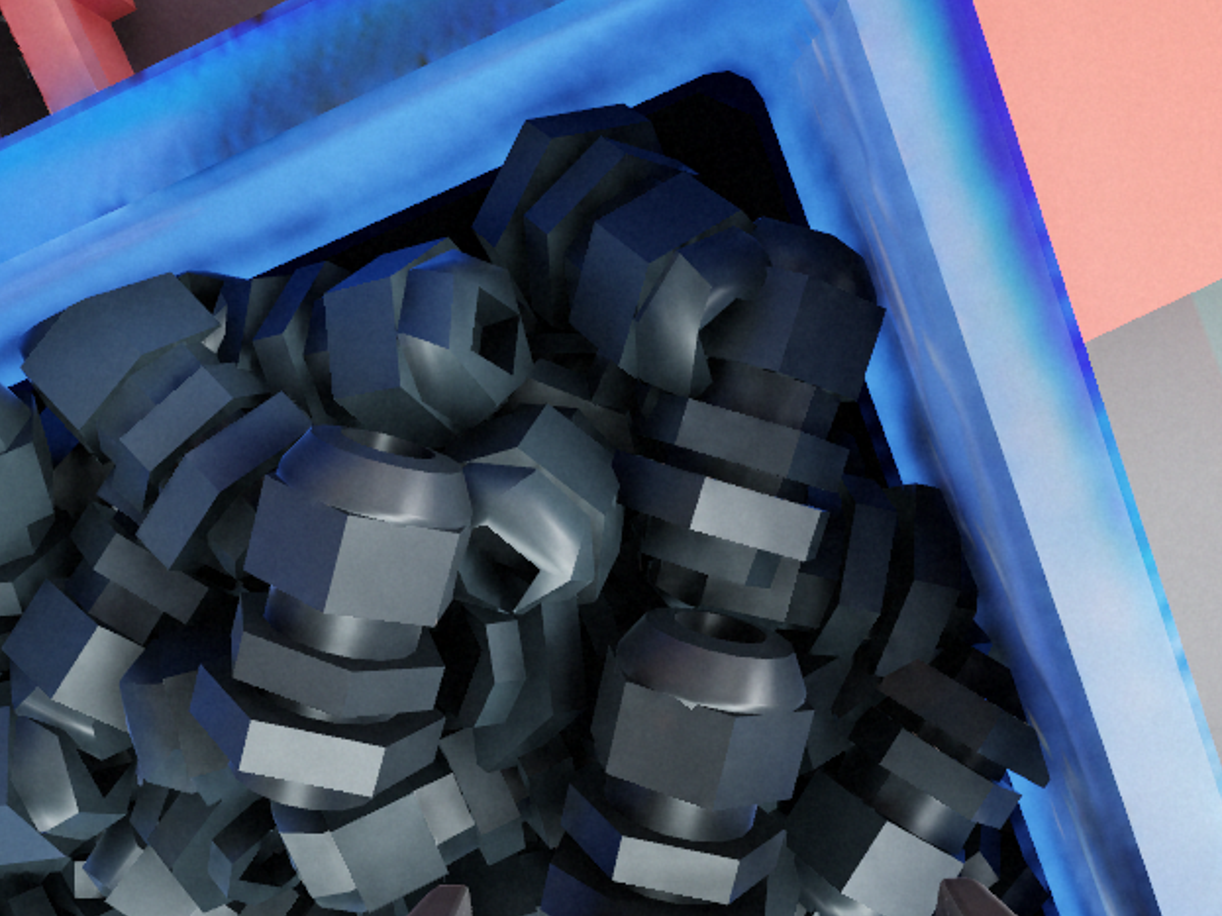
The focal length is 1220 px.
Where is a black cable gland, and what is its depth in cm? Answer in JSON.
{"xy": [695, 740], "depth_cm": 10.8}
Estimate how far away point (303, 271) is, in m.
0.129
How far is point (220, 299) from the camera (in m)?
0.130
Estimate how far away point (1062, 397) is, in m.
0.089
